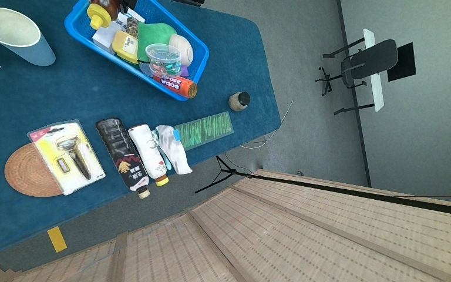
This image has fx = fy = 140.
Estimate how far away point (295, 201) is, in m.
1.052
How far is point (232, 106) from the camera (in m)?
0.704
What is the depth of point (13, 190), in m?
0.354
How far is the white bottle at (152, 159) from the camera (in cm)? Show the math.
True size ≈ 20.6 cm
Edges: (136, 125), (162, 180)
Size in pixels = √((162 - 136)² + (180 - 125)²) = 61 px
Depth = focal length · true size / size in pixels = 140 · 20.6 / 61 = 47.3 cm
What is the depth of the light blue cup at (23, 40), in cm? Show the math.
True size ≈ 8.5 cm
Edges: (15, 53), (34, 23)
Size in pixels = √((34 - 15)² + (53 - 23)²) = 36 px
Depth = focal length · true size / size in pixels = 140 · 8.5 / 36 = 33.1 cm
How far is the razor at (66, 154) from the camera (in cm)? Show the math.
True size ≈ 19.9 cm
Edges: (51, 123), (82, 187)
Size in pixels = √((82 - 51)² + (187 - 123)²) = 71 px
Depth = focal length · true size / size in pixels = 140 · 19.9 / 71 = 39.2 cm
